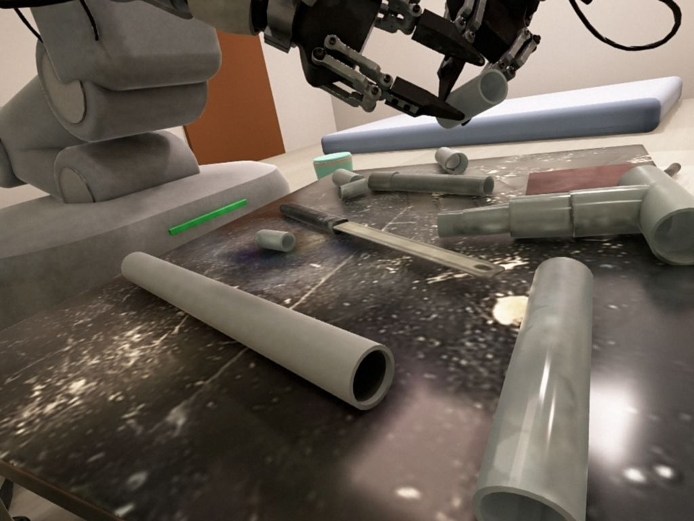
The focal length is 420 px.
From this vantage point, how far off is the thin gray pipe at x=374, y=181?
53.9 centimetres.
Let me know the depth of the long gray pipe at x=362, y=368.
18.8 centimetres.
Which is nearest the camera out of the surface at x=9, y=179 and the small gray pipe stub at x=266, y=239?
The small gray pipe stub at x=266, y=239.
